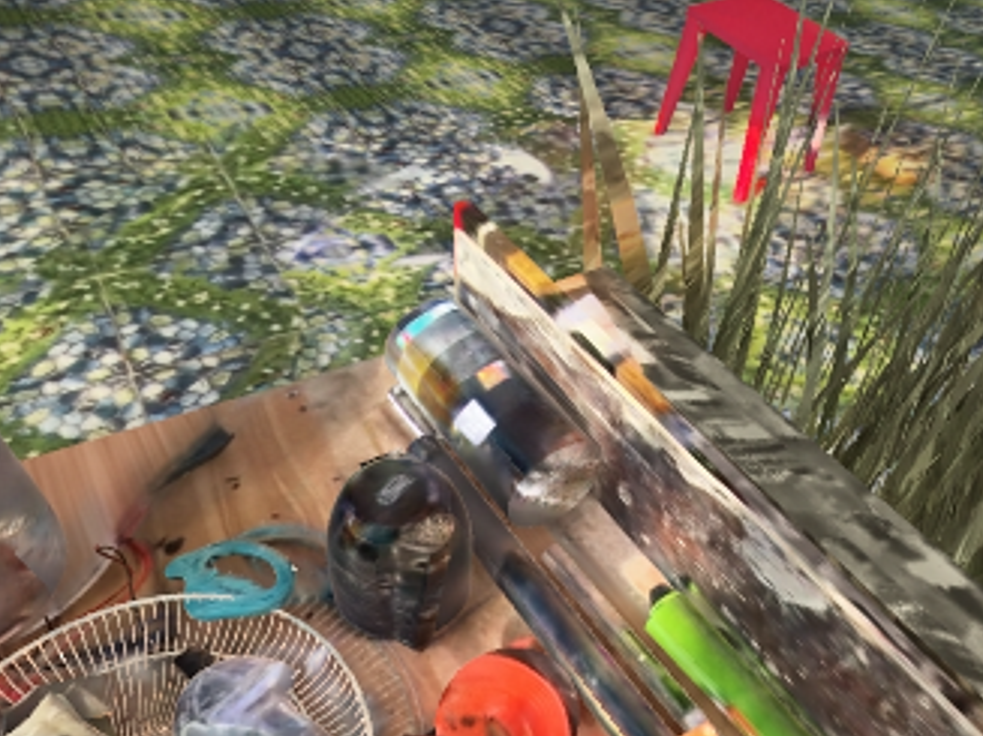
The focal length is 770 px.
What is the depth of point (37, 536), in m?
0.65
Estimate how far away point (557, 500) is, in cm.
78.7
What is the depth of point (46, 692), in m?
0.59
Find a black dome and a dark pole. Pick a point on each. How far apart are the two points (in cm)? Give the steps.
Black dome: at (428, 575), depth ≈ 64.1 cm
Dark pole: at (617, 713), depth ≈ 63.7 cm
Gap in the image plane ≈ 19.4 cm
Depth gap = 64.1 − 63.7 = 0.4 cm
Total distance = √(gap in the image plane² + depth gap²) = √(19.4² + 0.4²) = 19.4 cm
